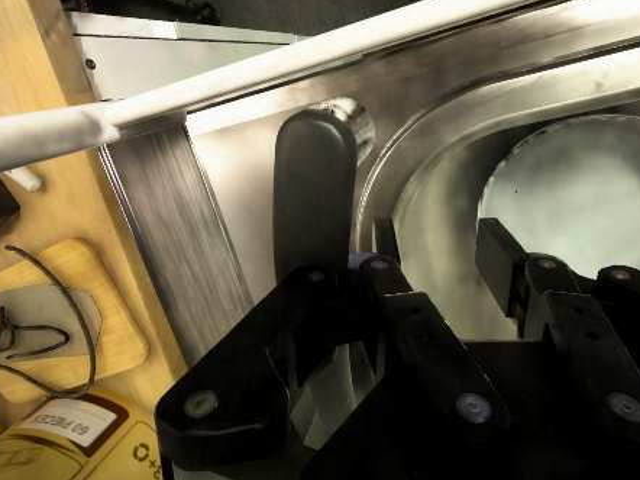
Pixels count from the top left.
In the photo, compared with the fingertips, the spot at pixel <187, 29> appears higher.
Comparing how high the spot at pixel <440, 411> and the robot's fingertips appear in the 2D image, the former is lower.
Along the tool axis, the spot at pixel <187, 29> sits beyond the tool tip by 325mm.
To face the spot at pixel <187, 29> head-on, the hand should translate 209mm left and 95mm up.
